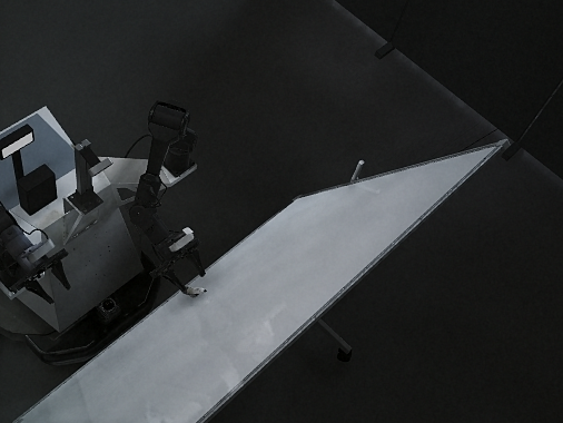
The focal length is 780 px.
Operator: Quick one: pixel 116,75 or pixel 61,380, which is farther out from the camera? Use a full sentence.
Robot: Of pixel 61,380 and pixel 116,75, the one with the larger depth is pixel 116,75.
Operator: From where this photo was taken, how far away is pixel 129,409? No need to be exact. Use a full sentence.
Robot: Pixel 129,409 lies at roughly 156 centimeters from the camera.
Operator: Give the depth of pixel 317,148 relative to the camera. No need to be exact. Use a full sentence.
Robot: The photo places pixel 317,148 at a depth of 348 centimeters.
